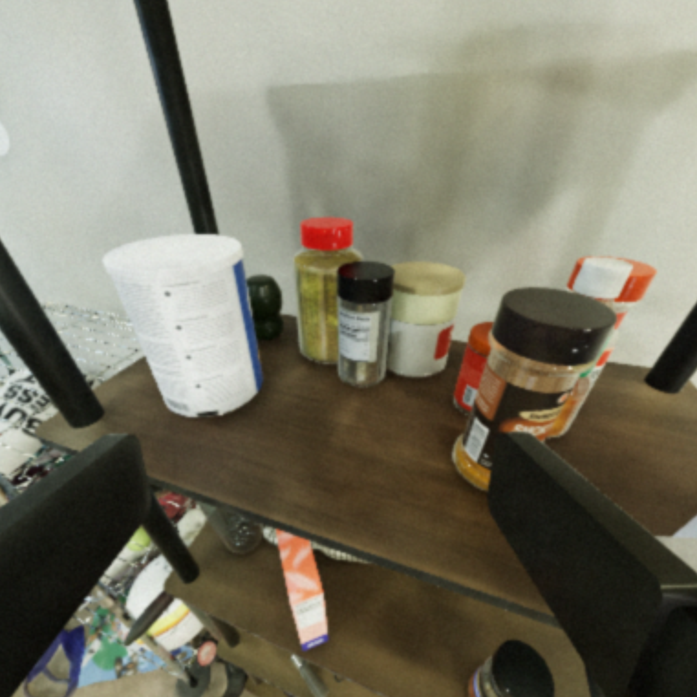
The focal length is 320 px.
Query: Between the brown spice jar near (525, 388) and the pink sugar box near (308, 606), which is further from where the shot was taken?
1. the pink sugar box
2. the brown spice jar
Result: 1.
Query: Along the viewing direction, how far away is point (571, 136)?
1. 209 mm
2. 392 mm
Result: 2.
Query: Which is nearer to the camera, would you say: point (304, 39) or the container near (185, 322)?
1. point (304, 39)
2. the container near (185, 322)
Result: 2.
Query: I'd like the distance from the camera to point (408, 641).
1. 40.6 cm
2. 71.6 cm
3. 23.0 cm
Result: 1.
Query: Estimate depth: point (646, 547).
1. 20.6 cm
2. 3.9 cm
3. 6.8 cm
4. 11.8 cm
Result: 2.
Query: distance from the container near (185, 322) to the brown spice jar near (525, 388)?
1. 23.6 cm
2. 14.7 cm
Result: 1.
